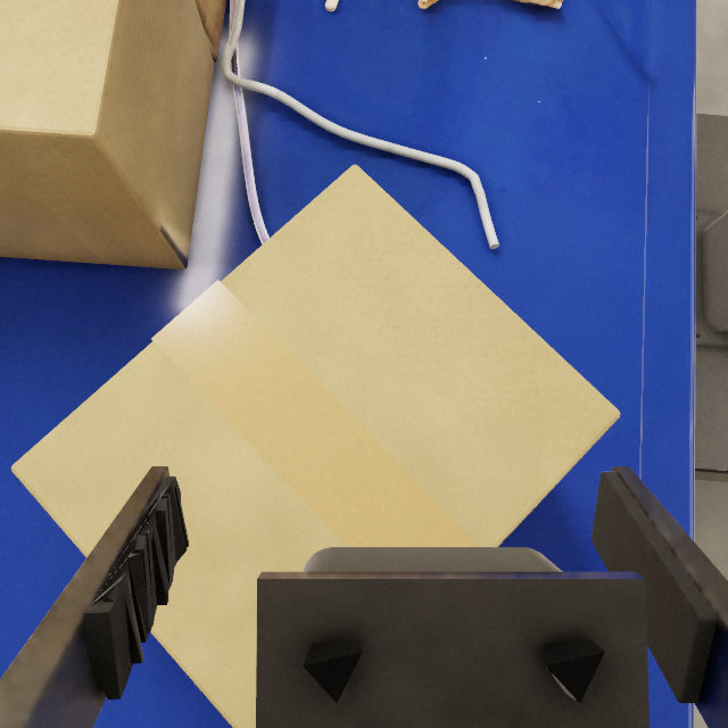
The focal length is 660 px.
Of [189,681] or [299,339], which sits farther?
[189,681]

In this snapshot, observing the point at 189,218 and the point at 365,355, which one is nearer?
the point at 365,355

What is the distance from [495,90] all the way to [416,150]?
0.10 meters

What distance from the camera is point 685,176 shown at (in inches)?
22.53

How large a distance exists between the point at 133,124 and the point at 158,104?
51 mm

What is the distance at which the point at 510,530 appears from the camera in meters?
0.34

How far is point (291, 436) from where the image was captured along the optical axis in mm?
343

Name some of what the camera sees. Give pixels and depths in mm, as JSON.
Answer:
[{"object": "light grey cable", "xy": [454, 165], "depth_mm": 553}]

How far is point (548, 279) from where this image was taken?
0.55 m

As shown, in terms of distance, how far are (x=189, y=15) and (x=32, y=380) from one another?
306 millimetres

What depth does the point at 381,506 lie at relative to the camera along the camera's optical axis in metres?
0.34

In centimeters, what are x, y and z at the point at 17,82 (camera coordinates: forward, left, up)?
(35.2, 18.5, 15.1)

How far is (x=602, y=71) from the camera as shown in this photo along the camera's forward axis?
58.9 centimetres

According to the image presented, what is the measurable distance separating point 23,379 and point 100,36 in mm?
279

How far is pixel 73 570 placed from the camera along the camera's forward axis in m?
0.49

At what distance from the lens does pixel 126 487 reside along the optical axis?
337 mm

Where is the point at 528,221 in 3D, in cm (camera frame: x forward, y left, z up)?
(55.6, -13.9, 12.1)

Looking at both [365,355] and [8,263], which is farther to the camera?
[8,263]
